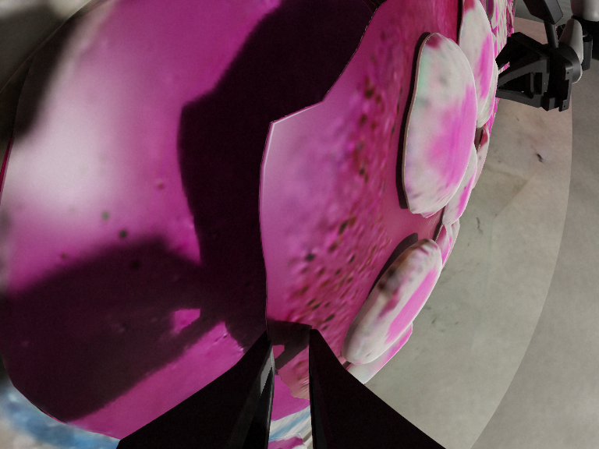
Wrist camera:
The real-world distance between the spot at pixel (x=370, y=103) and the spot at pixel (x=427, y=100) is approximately 30 millimetres.
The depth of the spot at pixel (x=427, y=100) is 83 millimetres.
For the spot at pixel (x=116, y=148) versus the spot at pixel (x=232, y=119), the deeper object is the spot at pixel (x=232, y=119).
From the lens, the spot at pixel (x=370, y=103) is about 68 millimetres away.
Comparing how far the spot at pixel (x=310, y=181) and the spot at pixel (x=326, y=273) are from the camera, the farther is the spot at pixel (x=326, y=273).
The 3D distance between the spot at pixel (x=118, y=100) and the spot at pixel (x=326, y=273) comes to 81 millimetres.
